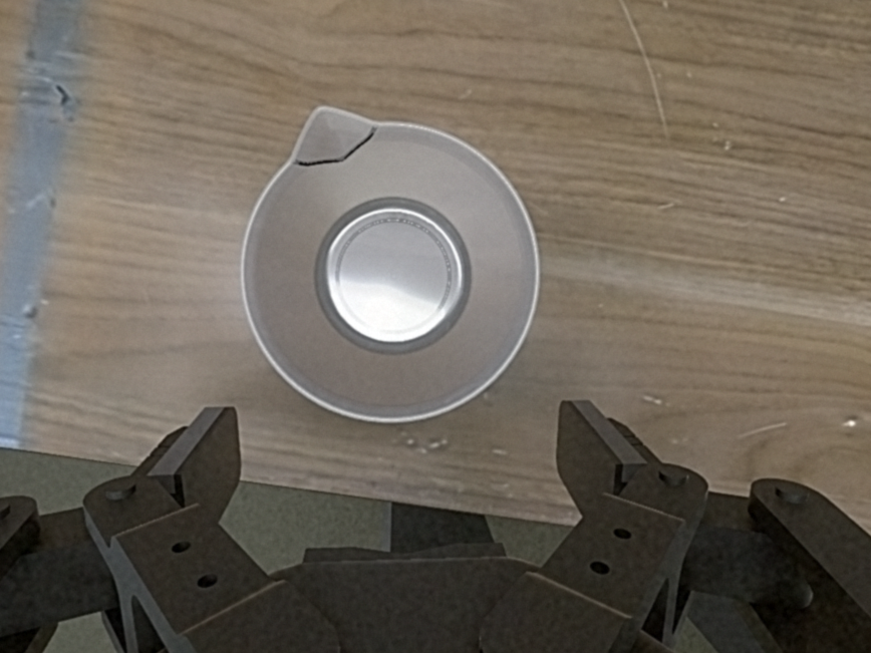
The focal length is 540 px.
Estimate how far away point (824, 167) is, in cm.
23.5
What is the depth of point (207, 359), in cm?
23.2
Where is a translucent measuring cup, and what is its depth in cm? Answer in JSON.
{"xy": [404, 263], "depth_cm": 23.0}
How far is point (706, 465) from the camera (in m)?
0.243
